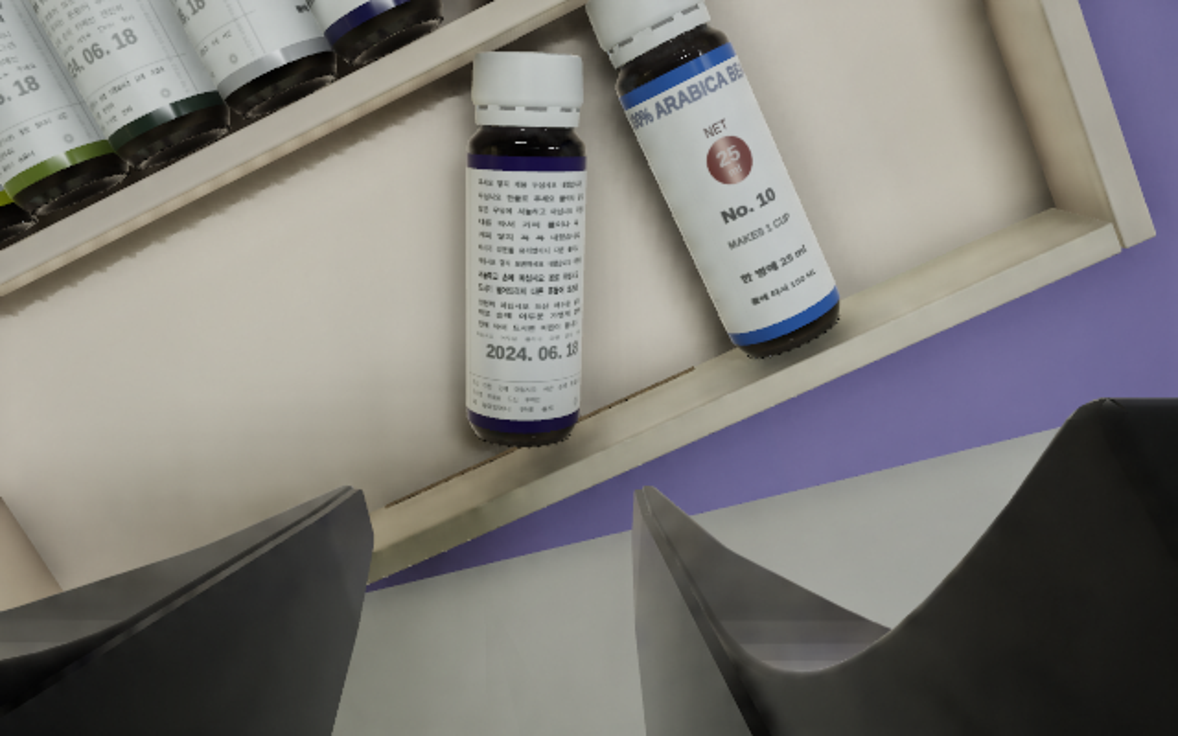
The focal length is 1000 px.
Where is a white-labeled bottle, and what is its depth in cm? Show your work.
Location: (523, 368)
Edge pixels: (526, 127), (526, 447)
Span in pixels = 447 - 127 = 320 px
Actual span: about 6.3 cm
Depth = focal length * actual span / span in pixels = 1000 * 6.3 / 320 = 19.7 cm
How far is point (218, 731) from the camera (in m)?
0.085
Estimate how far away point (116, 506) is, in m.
0.236
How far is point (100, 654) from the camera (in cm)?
6.5
